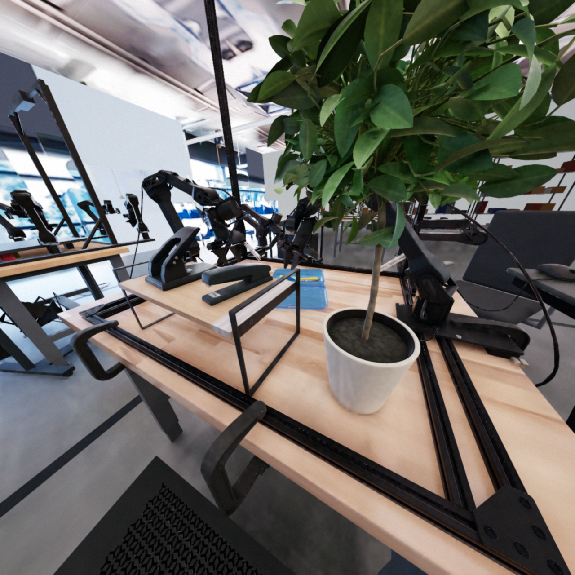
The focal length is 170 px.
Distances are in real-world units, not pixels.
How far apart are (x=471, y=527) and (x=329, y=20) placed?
432 millimetres

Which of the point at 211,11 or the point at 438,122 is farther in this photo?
the point at 211,11

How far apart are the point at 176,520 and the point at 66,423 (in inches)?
51.66

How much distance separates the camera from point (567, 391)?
1122 millimetres

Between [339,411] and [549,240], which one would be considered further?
[549,240]

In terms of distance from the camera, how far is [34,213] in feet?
3.821

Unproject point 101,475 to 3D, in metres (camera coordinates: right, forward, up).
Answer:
(-0.888, 0.832, -0.896)

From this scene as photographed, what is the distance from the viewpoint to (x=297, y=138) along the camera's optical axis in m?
0.188

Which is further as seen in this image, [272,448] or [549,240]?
[549,240]

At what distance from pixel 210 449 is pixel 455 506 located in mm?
273

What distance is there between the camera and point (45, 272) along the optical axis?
4.026 feet

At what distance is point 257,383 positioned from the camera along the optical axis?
33.2cm

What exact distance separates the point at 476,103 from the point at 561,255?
187.7 centimetres

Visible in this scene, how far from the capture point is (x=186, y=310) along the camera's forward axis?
303mm

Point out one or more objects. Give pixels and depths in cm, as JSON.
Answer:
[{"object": "wooden shelf stand", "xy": [259, 300], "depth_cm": 32.8}, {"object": "black hole punch", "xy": [175, 267], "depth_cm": 38.7}, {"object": "green potted plant", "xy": [475, 41], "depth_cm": 9.6}, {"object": "black stapler", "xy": [222, 275], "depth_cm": 31.7}]

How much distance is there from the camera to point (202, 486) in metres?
0.787

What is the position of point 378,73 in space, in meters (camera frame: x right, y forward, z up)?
(0.053, 0.101, 0.124)

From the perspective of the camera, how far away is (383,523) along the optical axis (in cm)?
18.5
